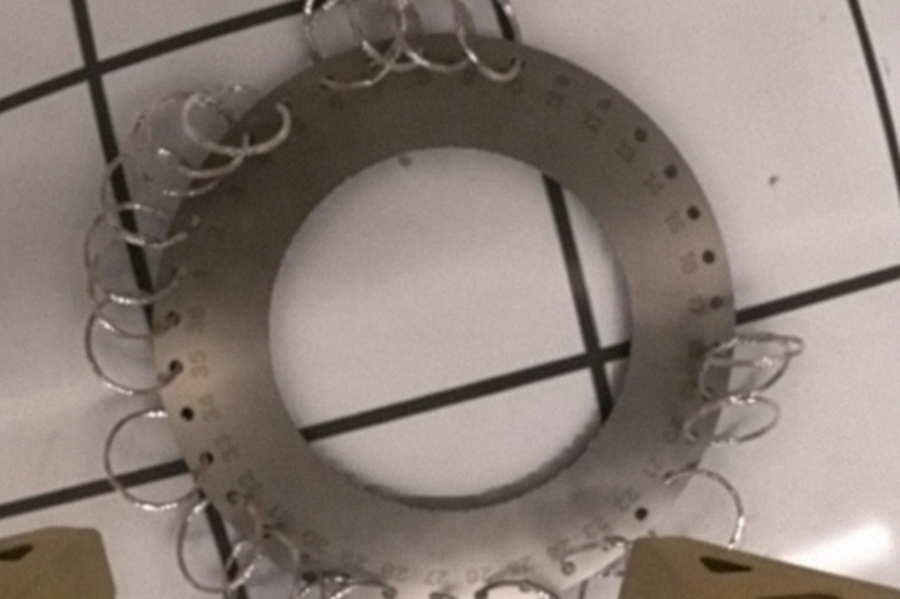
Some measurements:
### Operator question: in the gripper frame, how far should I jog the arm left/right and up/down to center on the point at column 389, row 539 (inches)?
right by 0.1 in; down by 2.3 in

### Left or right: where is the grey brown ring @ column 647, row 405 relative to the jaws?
right

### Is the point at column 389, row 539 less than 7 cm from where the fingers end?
nope

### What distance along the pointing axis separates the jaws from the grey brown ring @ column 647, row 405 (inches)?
3.3 in

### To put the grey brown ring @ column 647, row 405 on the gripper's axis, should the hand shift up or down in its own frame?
down

